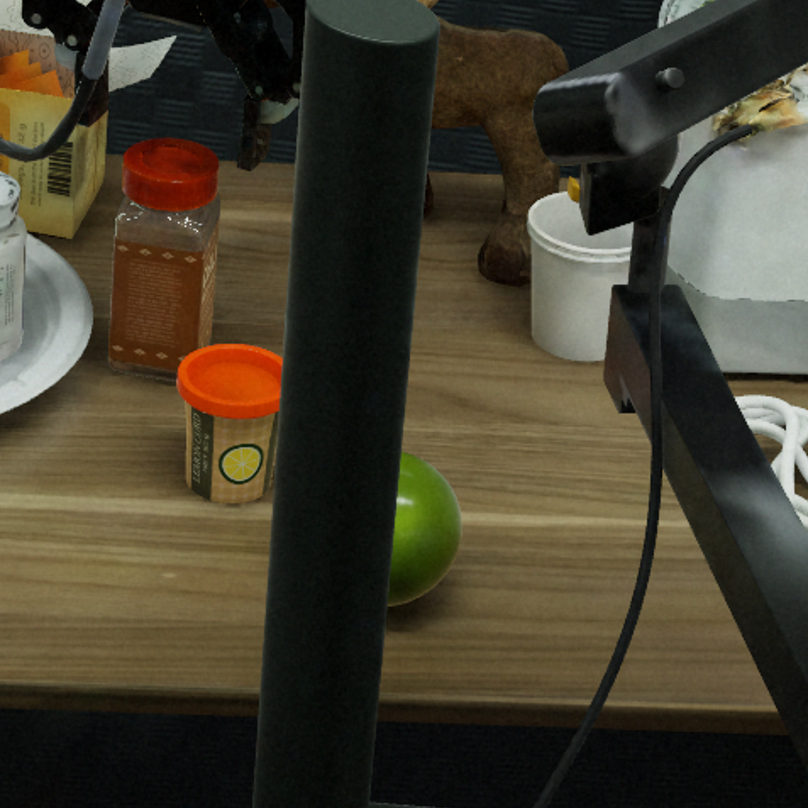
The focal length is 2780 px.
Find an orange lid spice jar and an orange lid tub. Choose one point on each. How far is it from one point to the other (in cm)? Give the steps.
Orange lid spice jar: pixel (173, 282), depth ≈ 127.5 cm
Orange lid tub: pixel (214, 441), depth ≈ 120.0 cm
Offset across the image ≈ 6.9 cm
Depth offset = 127.5 − 120.0 = 7.5 cm
Total distance = √(offset across the image² + depth offset²) = √(6.9² + 7.5²) = 10.2 cm
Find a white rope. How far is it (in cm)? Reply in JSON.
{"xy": [796, 419], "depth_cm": 126.8}
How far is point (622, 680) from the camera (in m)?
1.13
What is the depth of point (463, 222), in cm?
146.5
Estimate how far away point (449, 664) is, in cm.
112.9
